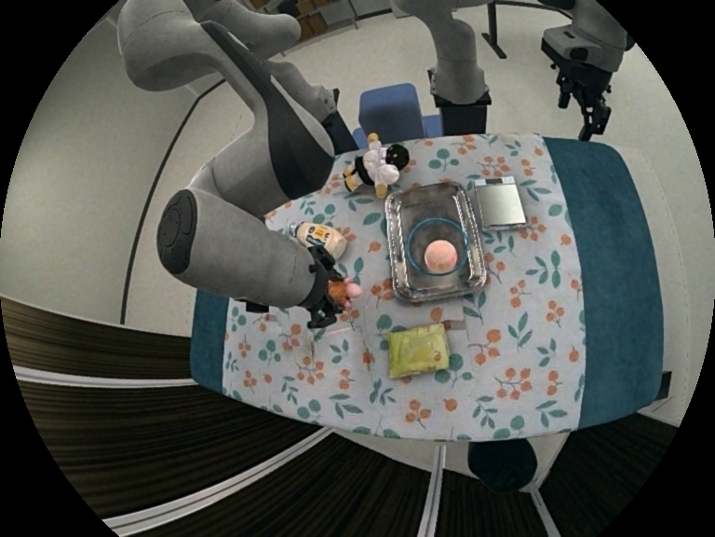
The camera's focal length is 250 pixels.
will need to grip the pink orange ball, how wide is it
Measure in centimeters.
6.1 cm
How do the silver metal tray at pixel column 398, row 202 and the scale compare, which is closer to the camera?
The scale
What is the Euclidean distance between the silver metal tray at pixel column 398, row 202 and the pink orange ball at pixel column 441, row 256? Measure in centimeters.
18.6 cm
